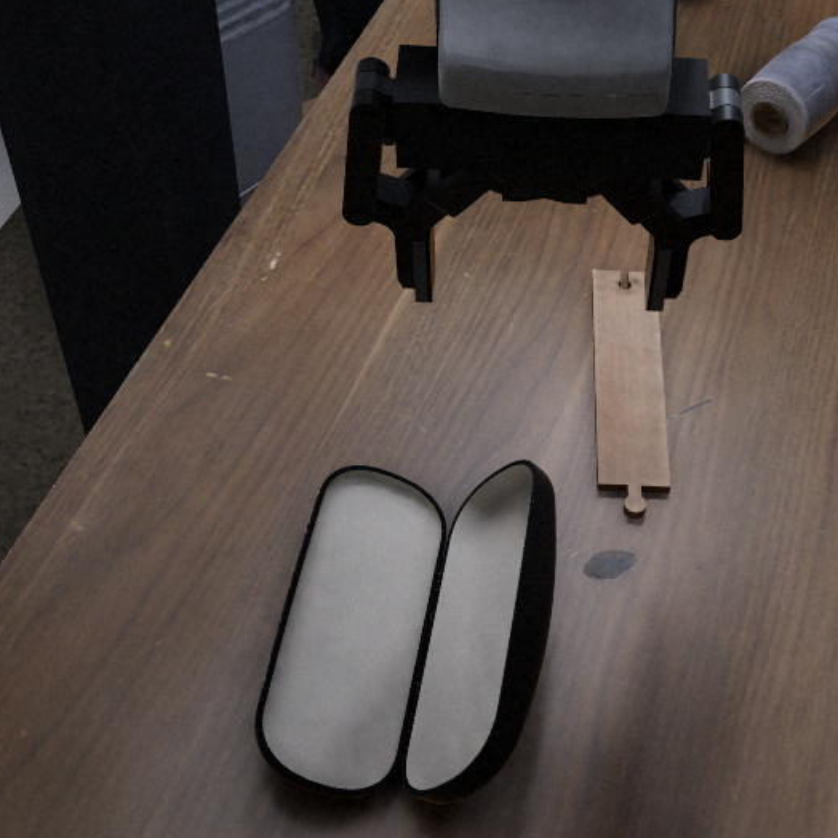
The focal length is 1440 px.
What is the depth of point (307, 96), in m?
2.255
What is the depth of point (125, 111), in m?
1.166
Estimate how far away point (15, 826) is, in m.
0.573
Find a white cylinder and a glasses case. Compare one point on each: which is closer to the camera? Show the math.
White cylinder: at (795, 91), depth ≈ 85.0 cm
Glasses case: at (335, 608), depth ≈ 63.5 cm
Compare the depths: 63.5 < 85.0
Closer: glasses case
